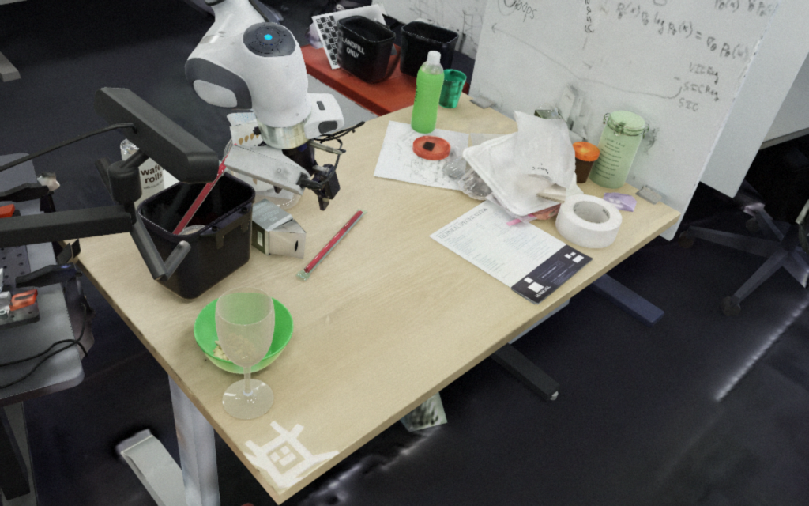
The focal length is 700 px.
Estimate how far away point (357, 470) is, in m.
1.867
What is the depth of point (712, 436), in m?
2.101
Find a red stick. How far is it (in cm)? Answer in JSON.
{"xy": [316, 262], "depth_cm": 135.0}
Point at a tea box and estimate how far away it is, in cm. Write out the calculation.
Location: (273, 228)
Opposite edges: (276, 253), (280, 207)
Span in the image = sqrt((280 - 276)**2 + (253 - 207)**2) = 46 px
Actual span ~ 9.2 cm
Depth = focal length * actual span / span in the image = 700 * 9.2 / 46 = 140.0 cm
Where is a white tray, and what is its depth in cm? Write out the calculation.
Location: (505, 180)
Opposite edges: (487, 140), (539, 211)
Span in the image = sqrt((539 - 487)**2 + (211 - 140)**2) = 88 px
Actual span ~ 20.4 cm
Depth = focal length * actual span / span in the image = 700 * 20.4 / 88 = 162.3 cm
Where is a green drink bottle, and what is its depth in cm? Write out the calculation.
Location: (427, 100)
Opposite edges: (421, 133), (432, 64)
Span in the image = sqrt((432 - 421)**2 + (133 - 64)**2) = 70 px
Actual span ~ 18.2 cm
Depth = focal length * actual span / span in the image = 700 * 18.2 / 70 = 182.0 cm
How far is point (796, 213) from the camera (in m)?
2.381
